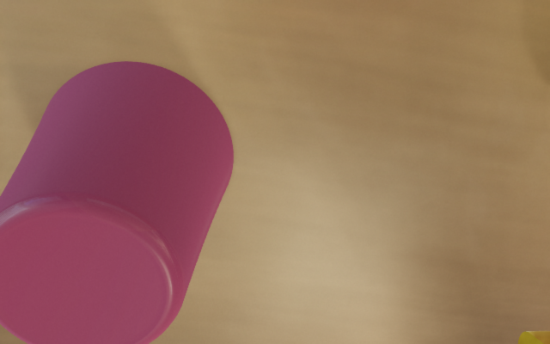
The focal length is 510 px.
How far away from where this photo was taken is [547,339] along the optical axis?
86 mm

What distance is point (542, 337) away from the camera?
0.087 meters

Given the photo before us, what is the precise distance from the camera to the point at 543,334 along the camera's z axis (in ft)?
0.291

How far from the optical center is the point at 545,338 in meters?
0.087
